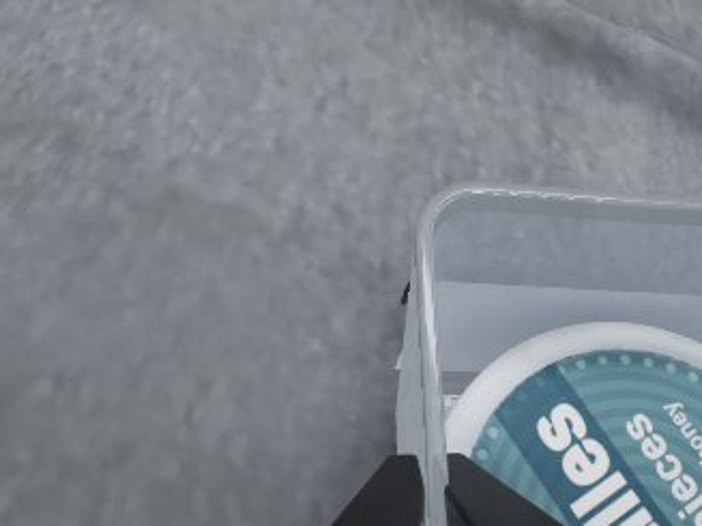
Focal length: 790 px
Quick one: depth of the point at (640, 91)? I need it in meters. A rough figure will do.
0.22 m
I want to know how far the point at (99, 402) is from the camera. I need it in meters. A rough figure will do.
0.17 m
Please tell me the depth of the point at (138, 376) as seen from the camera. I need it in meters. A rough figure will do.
0.18 m
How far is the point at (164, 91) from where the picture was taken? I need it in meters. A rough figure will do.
0.21 m
